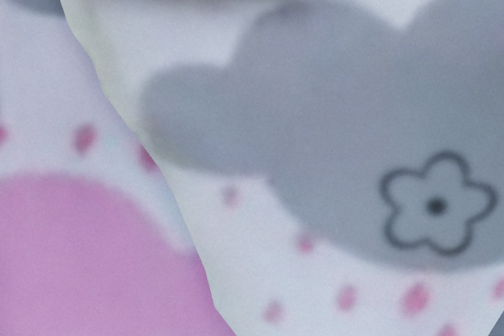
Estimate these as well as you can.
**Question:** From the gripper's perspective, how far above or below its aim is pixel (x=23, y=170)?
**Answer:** Offset is 10 millimeters up.

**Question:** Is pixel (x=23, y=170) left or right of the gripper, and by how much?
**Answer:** About 40 millimeters to the left.

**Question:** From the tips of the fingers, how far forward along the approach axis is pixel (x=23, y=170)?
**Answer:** Pixel (x=23, y=170) is 19 millimeters ahead.

